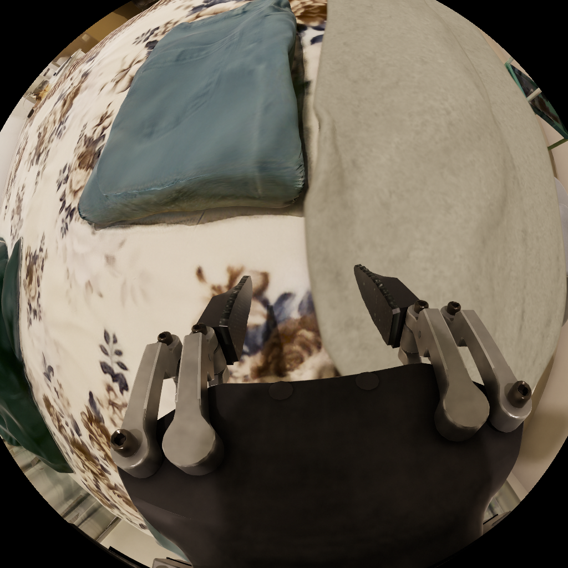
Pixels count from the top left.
Is the distance from the camera to point 361,282 greater than the distance to point 270,252? Return a boolean. -> False
Using depth, how far is point 105,198 from the folded blue jeans at pixel 218,124? Give it in mm. Just the number. -> 138
Tell me the distance from the camera to point 94,277. Give it in mm. Just the number. -> 206
